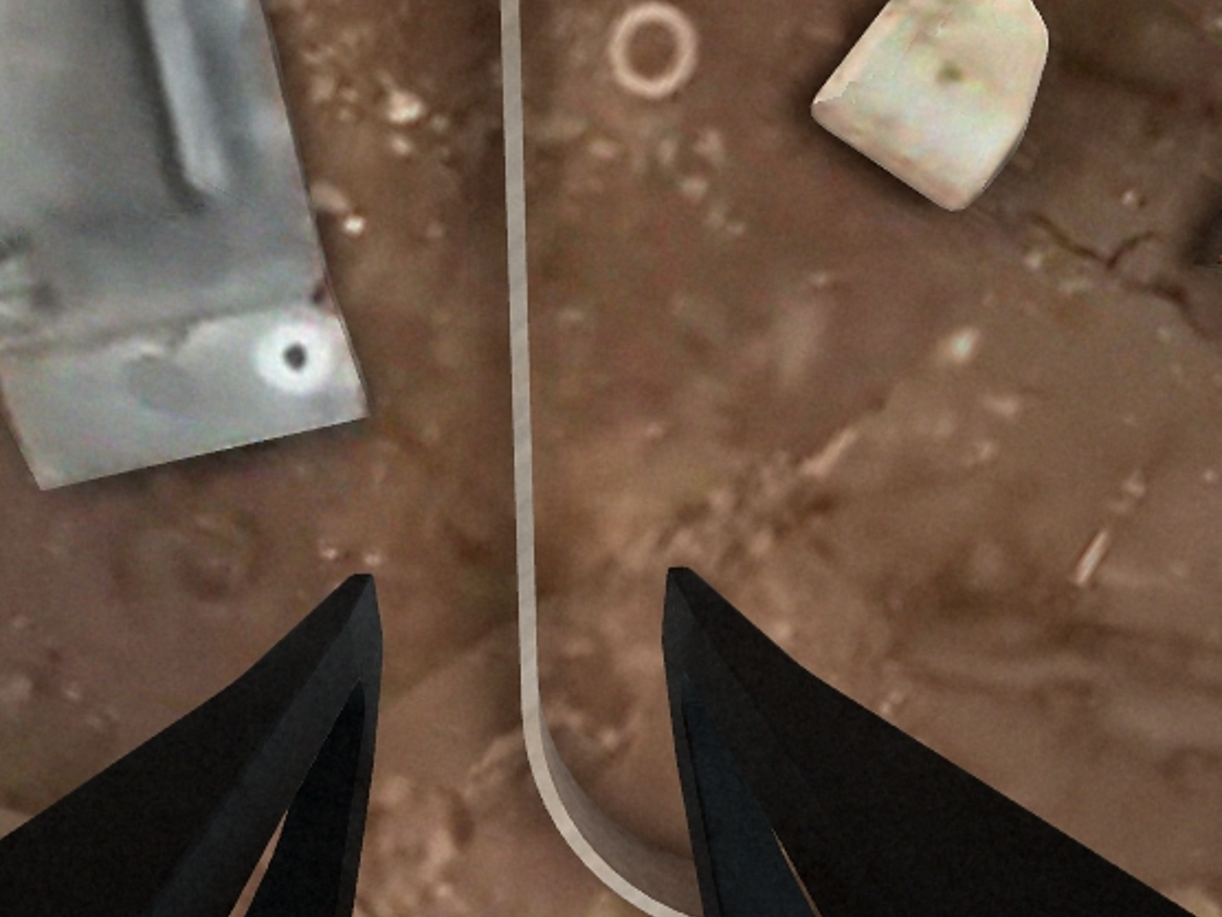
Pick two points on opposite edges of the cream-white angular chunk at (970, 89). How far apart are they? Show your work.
Real size ~ 3.3 cm
Opposite edges: (877, 17), (1023, 131)
Size in the image = sqrt((1023 - 877)**2 + (131 - 17)**2) = 185 px
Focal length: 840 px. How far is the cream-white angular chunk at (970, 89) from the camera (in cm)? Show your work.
Distance = focal length * real size / size in the image = 840 * 3.3 / 185 = 15.0 cm
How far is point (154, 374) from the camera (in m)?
0.160
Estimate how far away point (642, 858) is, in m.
0.173
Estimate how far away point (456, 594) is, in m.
0.173
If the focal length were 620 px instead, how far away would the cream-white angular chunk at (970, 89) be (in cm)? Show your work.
Distance = focal length * real size / size in the image = 620 * 3.3 / 185 = 11.1 cm
